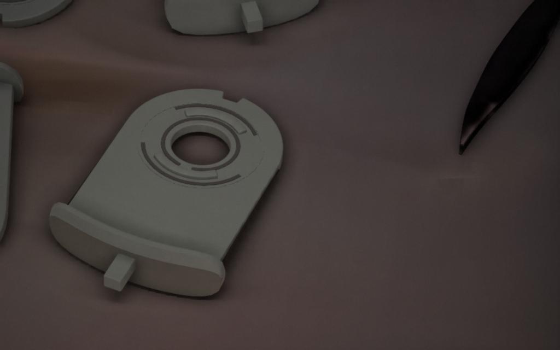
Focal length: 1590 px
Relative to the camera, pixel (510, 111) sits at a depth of 571 mm.
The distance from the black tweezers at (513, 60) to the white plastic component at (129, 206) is 155 mm.
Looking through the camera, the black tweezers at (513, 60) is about 581 mm away.
